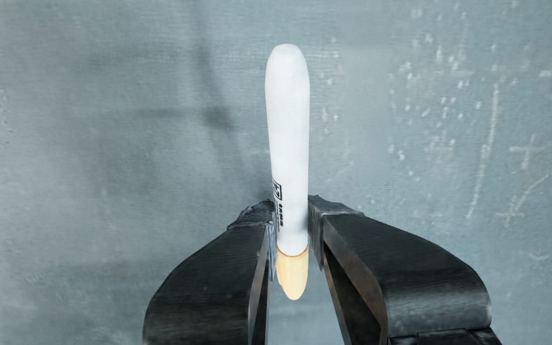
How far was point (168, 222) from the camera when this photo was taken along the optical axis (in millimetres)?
201

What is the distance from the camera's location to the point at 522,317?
10.05 inches

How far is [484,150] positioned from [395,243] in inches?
5.43

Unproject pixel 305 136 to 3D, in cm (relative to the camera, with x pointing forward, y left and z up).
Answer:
(9.9, -0.8, 1.0)

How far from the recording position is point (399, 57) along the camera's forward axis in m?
0.170

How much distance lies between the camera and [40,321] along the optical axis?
0.745 ft

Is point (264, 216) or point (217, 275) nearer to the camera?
point (217, 275)

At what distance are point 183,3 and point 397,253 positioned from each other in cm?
13.2

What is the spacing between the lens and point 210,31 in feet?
0.523

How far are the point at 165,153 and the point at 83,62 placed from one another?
0.054 m

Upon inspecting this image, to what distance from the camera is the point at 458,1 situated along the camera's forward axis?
16.1cm

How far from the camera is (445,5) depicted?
16.1cm

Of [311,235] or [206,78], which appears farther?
[206,78]

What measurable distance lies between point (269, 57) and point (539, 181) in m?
0.195

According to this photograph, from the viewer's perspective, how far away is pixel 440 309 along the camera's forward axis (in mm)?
67

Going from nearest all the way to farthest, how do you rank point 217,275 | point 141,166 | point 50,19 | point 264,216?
point 217,275 → point 264,216 → point 50,19 → point 141,166

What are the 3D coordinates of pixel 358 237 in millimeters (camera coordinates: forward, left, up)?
(94, -21, -17)
